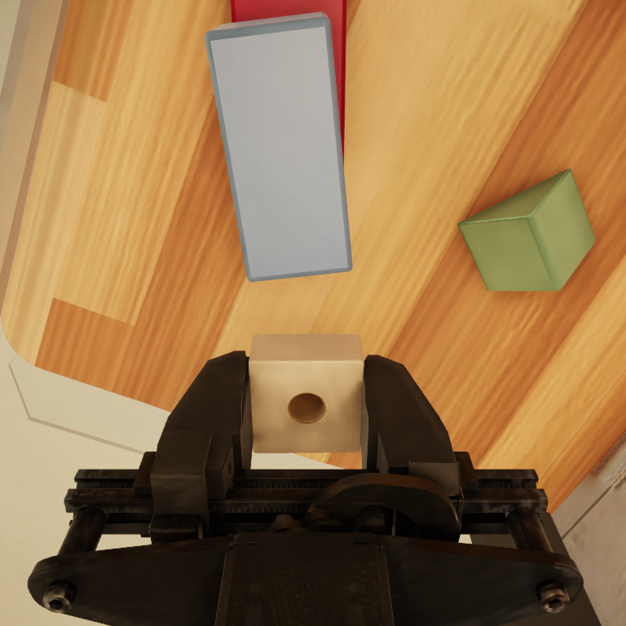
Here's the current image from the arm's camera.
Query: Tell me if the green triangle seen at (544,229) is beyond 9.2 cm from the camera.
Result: yep
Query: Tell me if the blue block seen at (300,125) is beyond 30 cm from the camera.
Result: nope
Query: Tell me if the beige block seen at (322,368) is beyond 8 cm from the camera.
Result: yep
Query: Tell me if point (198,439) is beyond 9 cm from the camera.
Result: yep
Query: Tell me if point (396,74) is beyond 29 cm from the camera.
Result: nope
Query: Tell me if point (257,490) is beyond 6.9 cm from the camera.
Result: yep
